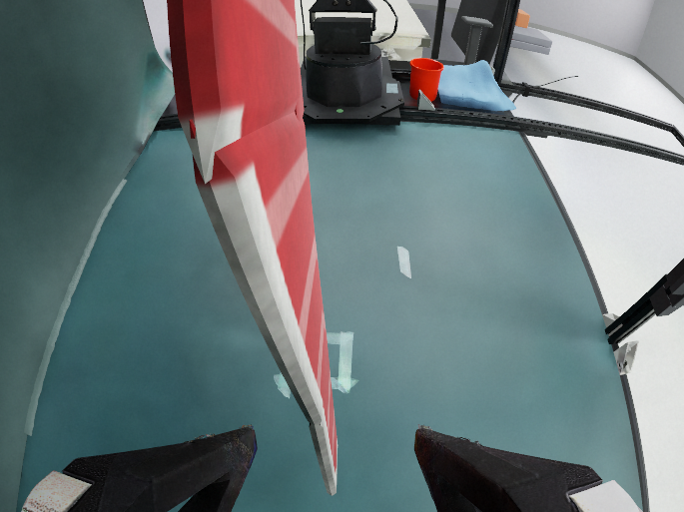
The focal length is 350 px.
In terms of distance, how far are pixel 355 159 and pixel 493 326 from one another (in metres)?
0.298

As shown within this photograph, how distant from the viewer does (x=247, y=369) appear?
0.312 meters

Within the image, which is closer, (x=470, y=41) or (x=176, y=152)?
(x=176, y=152)

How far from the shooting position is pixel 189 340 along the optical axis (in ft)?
1.076

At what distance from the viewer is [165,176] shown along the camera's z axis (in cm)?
48.3

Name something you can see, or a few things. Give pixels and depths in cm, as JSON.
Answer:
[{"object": "orange-red cup", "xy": [426, 71], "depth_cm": 54.6}, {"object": "red striped cloth", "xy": [240, 176], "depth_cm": 3.3}, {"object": "blue towel", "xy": [483, 92], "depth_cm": 60.0}]

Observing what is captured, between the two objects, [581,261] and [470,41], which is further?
[470,41]

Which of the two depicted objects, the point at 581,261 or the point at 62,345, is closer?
the point at 62,345

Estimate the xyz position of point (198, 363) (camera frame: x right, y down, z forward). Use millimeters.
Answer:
(-141, 105, 314)

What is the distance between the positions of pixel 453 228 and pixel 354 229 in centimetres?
12.1

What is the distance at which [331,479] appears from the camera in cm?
11.7

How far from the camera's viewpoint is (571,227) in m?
0.418

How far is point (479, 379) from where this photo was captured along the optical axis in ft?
0.990

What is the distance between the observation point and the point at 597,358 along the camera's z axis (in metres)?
0.303

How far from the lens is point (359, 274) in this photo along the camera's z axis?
1.229 ft

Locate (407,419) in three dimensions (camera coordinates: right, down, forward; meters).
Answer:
(0.058, 0.144, 0.283)

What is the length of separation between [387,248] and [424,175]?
143 mm

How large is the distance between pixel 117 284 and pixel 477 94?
2.199 feet
